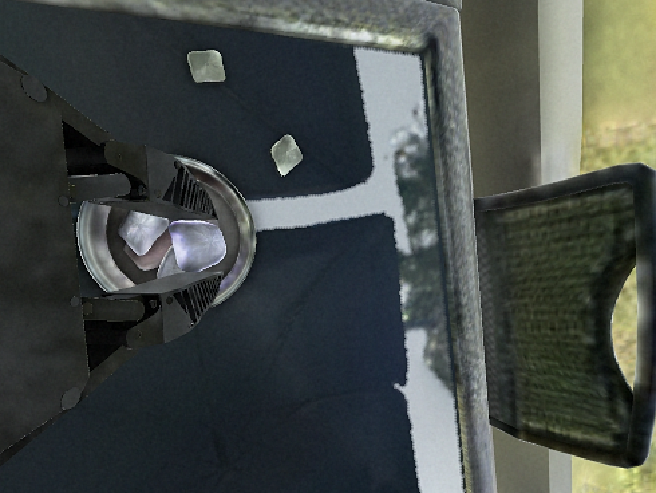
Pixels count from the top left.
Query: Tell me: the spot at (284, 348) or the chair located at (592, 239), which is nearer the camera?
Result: The spot at (284, 348)
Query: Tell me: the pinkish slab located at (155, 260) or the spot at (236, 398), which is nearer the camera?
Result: The pinkish slab located at (155, 260)
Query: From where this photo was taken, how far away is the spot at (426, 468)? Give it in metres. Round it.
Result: Roughly 0.38 metres
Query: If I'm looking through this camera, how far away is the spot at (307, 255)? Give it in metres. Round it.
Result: Roughly 0.28 metres
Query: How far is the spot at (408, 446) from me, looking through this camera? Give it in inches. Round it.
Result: Roughly 14 inches
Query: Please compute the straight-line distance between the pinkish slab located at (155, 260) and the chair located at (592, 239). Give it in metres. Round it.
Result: Roughly 0.58 metres
